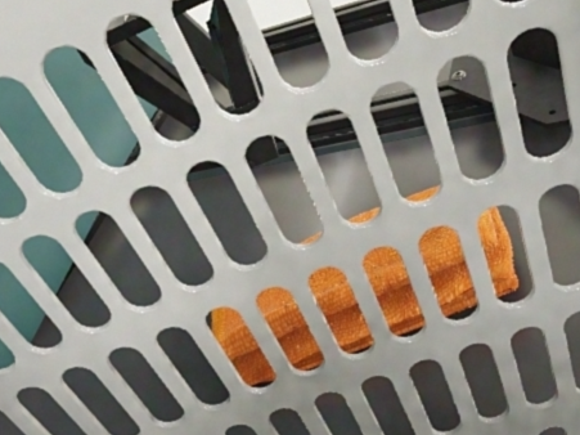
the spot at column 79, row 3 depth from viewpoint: 6 in
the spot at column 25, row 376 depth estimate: 8 in
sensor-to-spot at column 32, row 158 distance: 21 in
